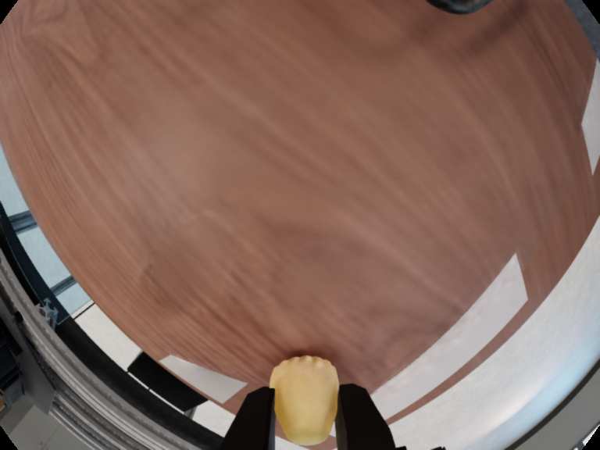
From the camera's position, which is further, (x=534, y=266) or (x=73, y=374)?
(x=73, y=374)

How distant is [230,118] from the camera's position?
8.3 cm

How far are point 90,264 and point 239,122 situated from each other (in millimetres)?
112

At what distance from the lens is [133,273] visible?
0.331ft

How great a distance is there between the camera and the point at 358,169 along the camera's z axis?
0.286ft

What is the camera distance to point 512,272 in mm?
97

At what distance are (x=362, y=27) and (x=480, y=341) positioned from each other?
0.559ft

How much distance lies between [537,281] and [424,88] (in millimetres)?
131

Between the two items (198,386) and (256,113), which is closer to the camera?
(256,113)

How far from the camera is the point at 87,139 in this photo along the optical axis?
84 millimetres

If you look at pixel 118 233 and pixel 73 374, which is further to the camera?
pixel 73 374

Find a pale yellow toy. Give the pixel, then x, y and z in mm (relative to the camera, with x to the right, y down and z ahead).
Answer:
[309,417], at (4, 71, 72)

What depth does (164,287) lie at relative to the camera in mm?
102

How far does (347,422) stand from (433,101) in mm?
123

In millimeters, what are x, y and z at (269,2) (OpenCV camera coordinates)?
(-12, -88, 70)

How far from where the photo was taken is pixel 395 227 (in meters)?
0.09

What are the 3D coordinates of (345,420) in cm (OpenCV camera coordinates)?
(1.6, 6.9, 6.8)

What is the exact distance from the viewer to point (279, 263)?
0.319ft
